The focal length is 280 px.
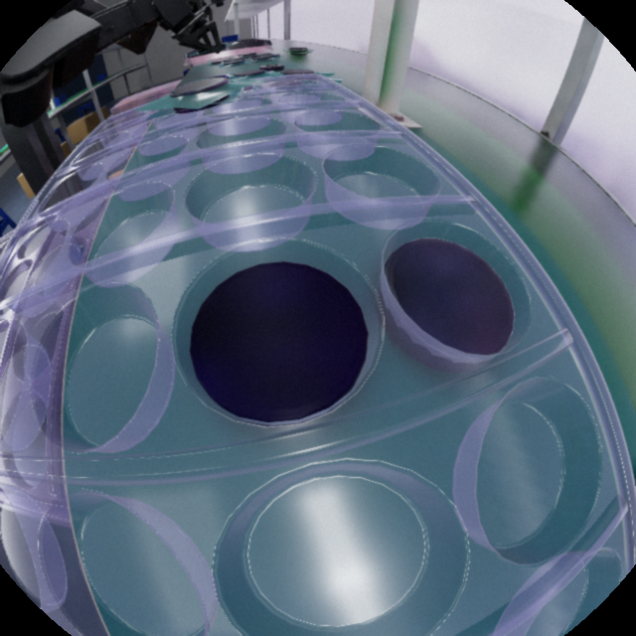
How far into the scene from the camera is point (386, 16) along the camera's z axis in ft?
0.49

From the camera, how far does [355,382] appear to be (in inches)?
3.36

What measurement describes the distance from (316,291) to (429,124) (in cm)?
30.0

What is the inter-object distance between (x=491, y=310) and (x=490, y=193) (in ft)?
0.46

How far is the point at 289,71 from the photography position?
366 millimetres

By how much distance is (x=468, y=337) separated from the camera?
0.303 ft

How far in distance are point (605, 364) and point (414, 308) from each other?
0.14 meters

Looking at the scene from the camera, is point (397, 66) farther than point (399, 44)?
Yes

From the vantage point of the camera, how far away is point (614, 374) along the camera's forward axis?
0.10 meters

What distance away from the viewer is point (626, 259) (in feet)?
0.54

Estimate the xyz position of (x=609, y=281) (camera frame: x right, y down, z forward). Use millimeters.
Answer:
(251, -31, 142)

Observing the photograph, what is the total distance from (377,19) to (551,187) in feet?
0.87

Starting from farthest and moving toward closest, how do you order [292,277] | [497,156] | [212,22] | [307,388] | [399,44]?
[212,22] → [497,156] → [399,44] → [292,277] → [307,388]

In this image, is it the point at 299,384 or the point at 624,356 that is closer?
the point at 299,384

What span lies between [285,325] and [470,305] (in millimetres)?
73

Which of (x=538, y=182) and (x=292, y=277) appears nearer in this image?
(x=292, y=277)

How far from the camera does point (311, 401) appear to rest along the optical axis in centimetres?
8.0

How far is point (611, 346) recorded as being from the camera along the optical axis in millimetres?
110

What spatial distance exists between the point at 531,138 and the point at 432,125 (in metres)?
0.28

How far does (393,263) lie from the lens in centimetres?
10.9

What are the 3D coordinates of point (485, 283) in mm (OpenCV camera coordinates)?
(74, -15, 106)

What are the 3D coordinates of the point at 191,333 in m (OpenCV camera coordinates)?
(-0.045, 0.005, 0.091)

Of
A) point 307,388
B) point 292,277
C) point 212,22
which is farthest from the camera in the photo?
point 212,22
